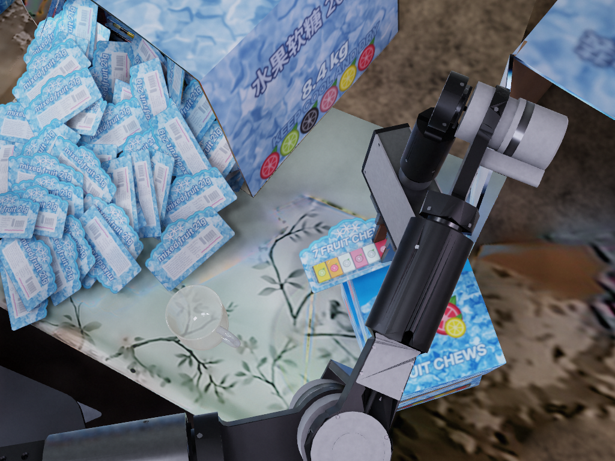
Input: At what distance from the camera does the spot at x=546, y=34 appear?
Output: Around 92.9 cm
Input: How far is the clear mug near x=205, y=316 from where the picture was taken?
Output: Around 113.3 cm
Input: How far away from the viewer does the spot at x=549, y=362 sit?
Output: Around 107.7 cm
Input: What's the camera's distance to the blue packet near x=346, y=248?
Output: Around 94.5 cm
